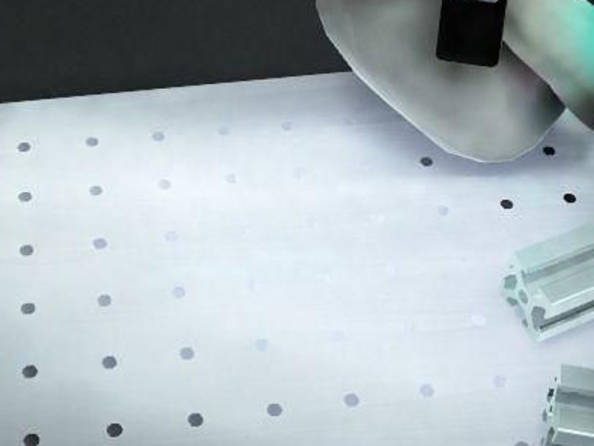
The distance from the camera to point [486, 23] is 0.376 m.
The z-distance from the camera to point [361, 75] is 0.431 m.
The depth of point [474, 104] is 0.408 m.
